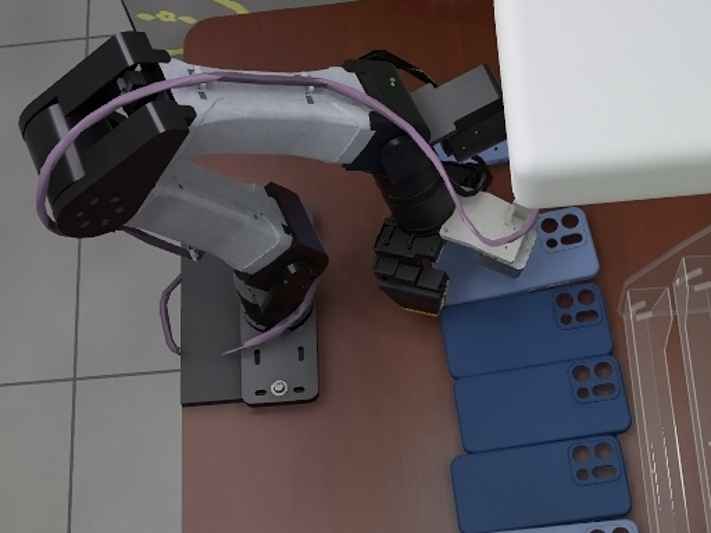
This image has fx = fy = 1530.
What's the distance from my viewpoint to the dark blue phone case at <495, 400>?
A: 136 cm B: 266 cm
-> A
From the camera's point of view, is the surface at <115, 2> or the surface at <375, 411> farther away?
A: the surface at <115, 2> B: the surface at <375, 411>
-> A
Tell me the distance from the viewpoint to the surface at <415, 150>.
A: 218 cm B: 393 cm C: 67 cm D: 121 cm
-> D
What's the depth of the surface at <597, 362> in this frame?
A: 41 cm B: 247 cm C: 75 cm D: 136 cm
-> D
